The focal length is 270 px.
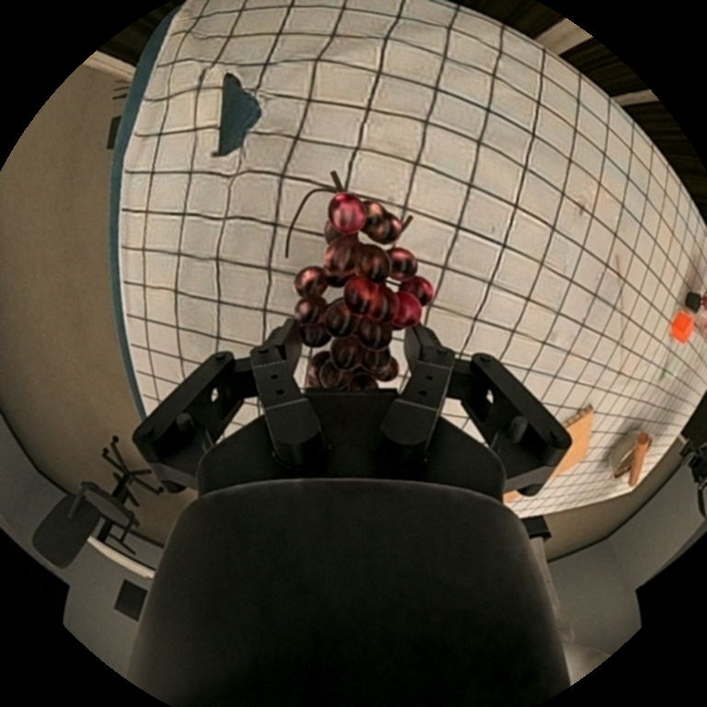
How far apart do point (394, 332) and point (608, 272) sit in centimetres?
26.2

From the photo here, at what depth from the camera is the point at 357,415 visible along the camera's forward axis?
7.8cm

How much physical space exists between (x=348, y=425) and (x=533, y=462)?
0.189ft

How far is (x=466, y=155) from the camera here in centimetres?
16.7

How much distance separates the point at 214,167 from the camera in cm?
17.1

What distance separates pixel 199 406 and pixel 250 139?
20.6 cm

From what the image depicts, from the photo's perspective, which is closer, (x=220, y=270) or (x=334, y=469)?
(x=334, y=469)

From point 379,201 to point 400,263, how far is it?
0.098 m

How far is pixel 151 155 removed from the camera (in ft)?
0.511

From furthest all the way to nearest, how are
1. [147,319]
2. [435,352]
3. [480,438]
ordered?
[480,438] → [147,319] → [435,352]

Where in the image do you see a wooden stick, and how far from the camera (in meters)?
(634, 472), 0.310 meters

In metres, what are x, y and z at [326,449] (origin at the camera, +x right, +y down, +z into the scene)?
(-0.007, 0.024, 0.065)

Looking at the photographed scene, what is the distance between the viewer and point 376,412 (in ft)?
0.261

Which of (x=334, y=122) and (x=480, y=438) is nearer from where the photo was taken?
(x=334, y=122)

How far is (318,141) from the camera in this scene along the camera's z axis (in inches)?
6.52

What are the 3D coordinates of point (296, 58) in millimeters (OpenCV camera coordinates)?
(-46, -238, 125)

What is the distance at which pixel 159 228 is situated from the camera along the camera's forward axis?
19.2 cm

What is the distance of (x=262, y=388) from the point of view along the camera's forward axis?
0.260 feet
